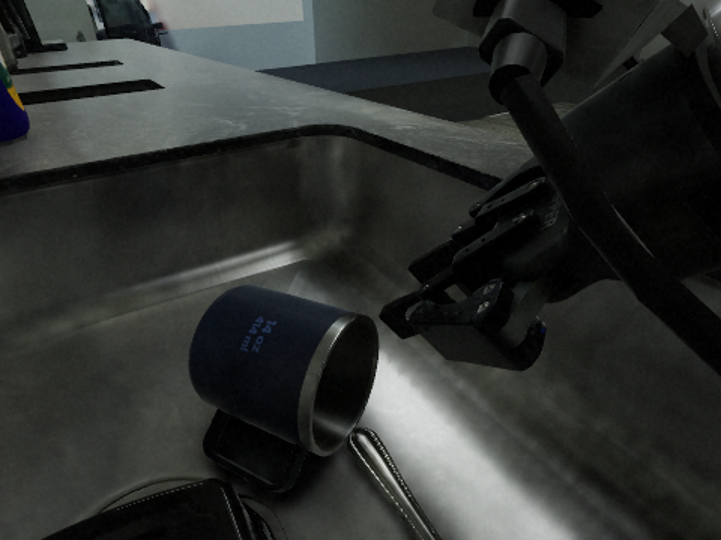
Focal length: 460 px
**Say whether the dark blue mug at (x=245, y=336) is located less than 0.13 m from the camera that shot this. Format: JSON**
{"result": false}

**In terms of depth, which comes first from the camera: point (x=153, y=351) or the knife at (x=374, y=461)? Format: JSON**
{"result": "knife at (x=374, y=461)"}

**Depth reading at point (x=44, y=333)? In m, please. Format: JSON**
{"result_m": 0.400}

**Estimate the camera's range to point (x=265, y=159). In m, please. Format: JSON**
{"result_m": 0.463}

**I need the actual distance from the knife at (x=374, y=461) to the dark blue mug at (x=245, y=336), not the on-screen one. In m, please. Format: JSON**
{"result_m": 0.110}

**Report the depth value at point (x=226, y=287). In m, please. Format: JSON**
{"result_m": 0.464}

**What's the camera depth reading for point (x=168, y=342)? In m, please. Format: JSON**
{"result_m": 0.390}

